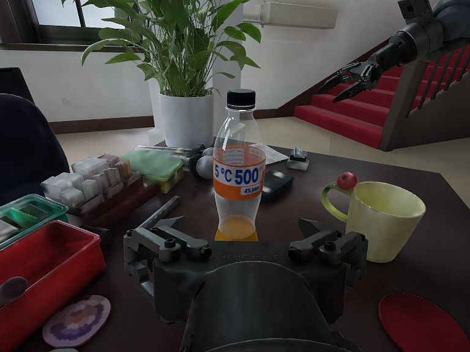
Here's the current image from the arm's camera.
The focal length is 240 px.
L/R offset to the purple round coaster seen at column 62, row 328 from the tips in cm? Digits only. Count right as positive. -19.8
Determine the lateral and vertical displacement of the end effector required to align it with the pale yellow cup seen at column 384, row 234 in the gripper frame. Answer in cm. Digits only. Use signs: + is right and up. [20.1, -5.3]
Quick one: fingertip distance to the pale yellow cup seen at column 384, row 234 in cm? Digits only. 22.7
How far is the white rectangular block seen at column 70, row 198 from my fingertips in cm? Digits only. 30.4
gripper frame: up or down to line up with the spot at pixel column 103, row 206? down
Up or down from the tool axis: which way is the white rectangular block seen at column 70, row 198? down
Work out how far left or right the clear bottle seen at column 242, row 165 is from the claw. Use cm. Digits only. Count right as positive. 0.2
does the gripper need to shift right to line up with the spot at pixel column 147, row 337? no
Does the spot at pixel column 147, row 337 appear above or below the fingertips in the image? below
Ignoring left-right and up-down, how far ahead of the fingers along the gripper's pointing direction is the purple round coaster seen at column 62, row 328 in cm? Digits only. 2.1
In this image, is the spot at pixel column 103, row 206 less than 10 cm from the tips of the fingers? no
